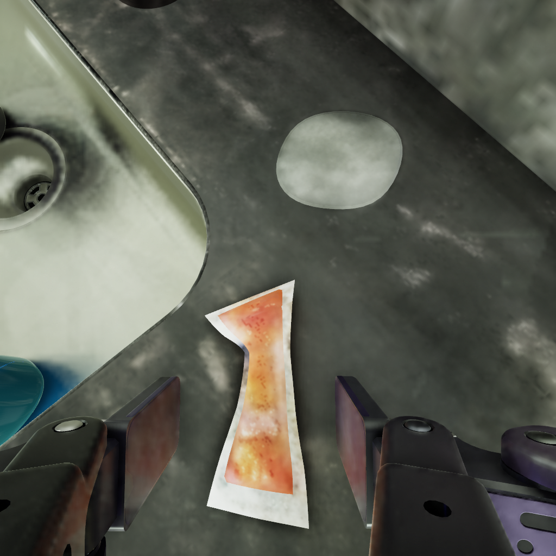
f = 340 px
Please report the distance between the lens and the spot at pixel (482, 428). Measure in m. Roughly is fine. Answer in a sentence.
=> The z-distance from the camera to the spot at pixel (482, 428) is 0.13 m.
Give me the depth of the spot at pixel (245, 124). Measure in m. Roughly is fine. Answer in a sentence.
=> From the lens, the spot at pixel (245, 124) is about 0.17 m away.
Tell me: the spot at pixel (337, 23) or the spot at pixel (226, 450), which is nearer the camera? Answer in a sentence.
=> When the spot at pixel (337, 23) and the spot at pixel (226, 450) are compared by distance to the camera, the closer is the spot at pixel (226, 450).
